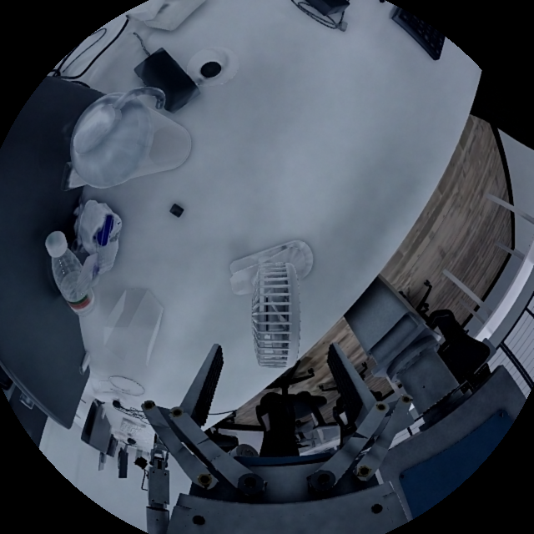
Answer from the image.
### Gripper aimed at the small white desk fan, within 3.6 centimeters?
yes

### What's the camera depth reading for the small white desk fan? Roughly is fine.
23 centimeters

### How far is the empty clear plastic container at (125, 327) from the end effector fingertips? Roughly is fine.
23 centimeters

### Looking at the image, is the white round cable grommet at (211, 66) situated on the gripper's left or right?
left

### State the distance between the gripper fingertips and the spot at (236, 283). Roughly is fine.
15 centimeters

### How far is it, along the gripper's heading, from the fingertips to the white round cable grommet at (211, 66)? Roughly is fine.
6 centimeters

### What's the left-right separation from the fingertips to the spot at (379, 285)? Roughly is fine.
right 26 centimeters

